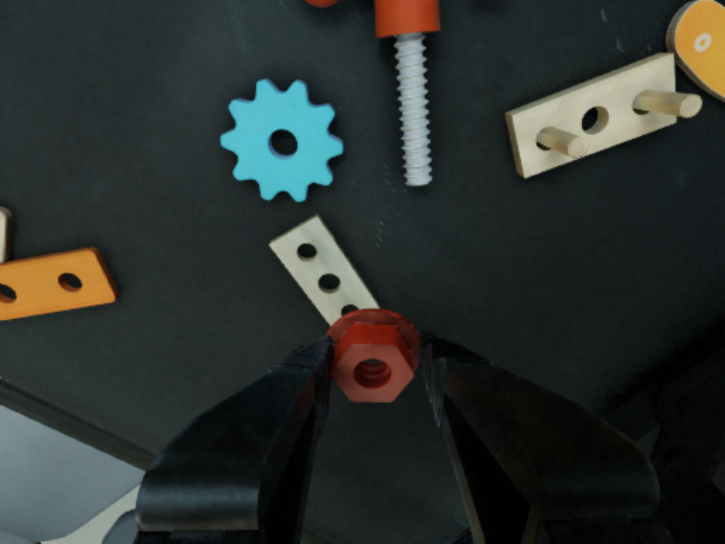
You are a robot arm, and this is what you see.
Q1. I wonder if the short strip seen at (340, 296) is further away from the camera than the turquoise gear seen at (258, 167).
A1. Yep.

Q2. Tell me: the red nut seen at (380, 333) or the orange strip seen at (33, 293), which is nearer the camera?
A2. red nut

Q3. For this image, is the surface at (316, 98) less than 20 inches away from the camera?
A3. Yep.

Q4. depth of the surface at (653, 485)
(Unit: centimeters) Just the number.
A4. 6.8

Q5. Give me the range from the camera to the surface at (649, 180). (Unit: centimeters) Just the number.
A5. 21.5

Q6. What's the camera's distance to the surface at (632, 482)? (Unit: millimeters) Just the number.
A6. 68

